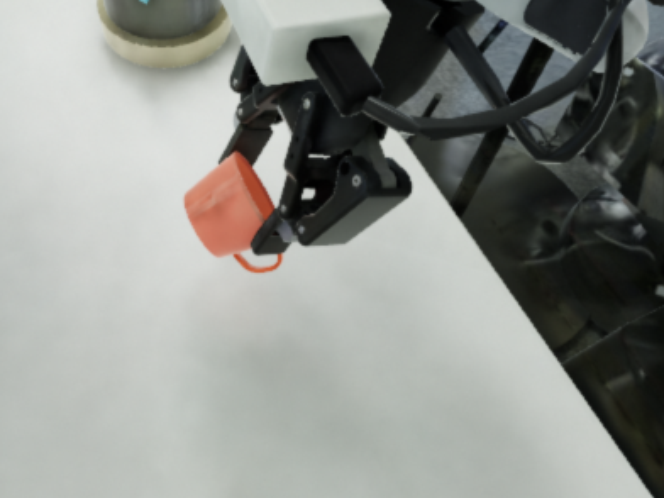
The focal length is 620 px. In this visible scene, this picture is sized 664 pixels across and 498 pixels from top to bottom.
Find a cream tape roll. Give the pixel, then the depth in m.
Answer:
(173,49), 0.488 m

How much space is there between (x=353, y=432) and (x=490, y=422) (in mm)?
86

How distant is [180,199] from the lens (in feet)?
1.483

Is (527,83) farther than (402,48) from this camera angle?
Yes

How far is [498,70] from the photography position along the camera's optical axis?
156.4 centimetres

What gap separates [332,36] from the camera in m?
0.177

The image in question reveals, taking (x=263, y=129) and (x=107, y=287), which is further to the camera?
(x=107, y=287)

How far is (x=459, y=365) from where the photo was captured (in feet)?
1.405

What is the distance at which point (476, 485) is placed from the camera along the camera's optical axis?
39.6 cm

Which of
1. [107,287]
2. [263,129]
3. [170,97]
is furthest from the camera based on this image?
[170,97]

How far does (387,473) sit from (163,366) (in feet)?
0.499

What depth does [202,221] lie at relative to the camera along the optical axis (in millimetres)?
347

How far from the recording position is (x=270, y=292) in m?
0.430

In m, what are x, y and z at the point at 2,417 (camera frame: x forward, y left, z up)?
(0.365, 0.206, -0.106)

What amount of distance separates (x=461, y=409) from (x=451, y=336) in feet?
0.156

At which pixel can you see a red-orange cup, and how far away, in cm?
(222, 193), 34.2 cm

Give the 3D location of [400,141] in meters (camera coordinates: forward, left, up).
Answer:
(0.504, -0.051, 0.086)

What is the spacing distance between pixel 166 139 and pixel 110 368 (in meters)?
0.185

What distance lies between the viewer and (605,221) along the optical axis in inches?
51.04
